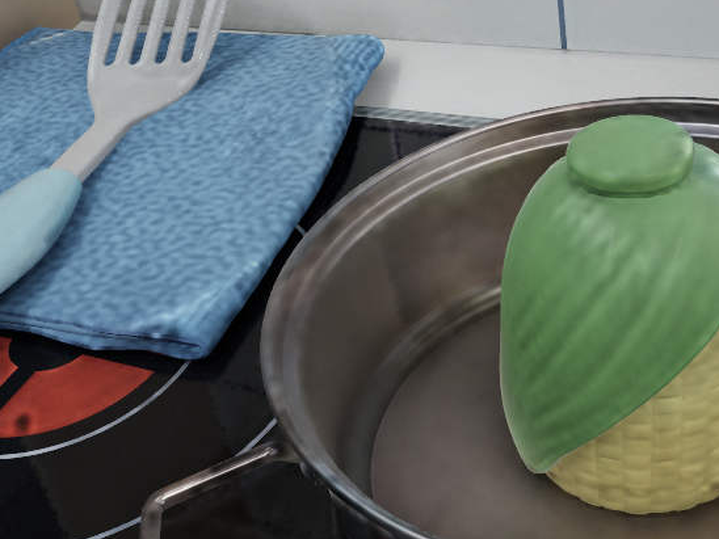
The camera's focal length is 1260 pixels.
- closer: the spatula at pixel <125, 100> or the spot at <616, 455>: the spot at <616, 455>
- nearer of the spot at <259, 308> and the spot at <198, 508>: the spot at <198, 508>
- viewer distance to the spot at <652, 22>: 28.6cm
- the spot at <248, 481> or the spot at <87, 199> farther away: the spot at <87, 199>
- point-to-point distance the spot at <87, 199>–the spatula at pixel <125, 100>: 4.0cm
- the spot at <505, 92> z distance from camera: 28.9cm
